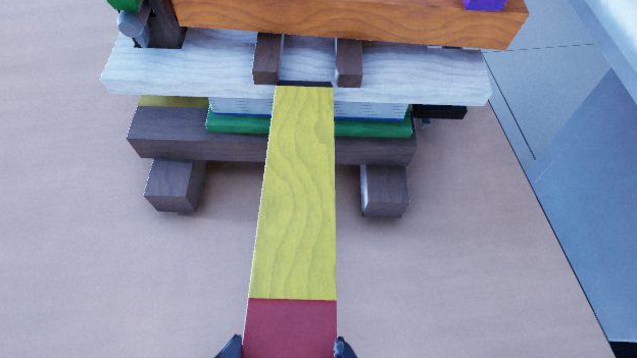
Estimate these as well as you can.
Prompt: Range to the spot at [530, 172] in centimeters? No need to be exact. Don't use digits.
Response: seventy-one centimetres

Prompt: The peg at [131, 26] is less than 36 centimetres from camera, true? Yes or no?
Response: yes

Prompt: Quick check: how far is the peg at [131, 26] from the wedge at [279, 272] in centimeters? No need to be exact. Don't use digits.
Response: twelve centimetres

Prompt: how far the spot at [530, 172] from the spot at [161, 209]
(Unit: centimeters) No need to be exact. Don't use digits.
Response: seventy-three centimetres

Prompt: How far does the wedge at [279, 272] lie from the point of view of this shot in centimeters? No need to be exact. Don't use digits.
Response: eleven centimetres

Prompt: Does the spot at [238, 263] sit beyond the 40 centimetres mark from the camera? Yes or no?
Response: no

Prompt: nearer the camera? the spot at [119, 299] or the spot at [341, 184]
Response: the spot at [119, 299]

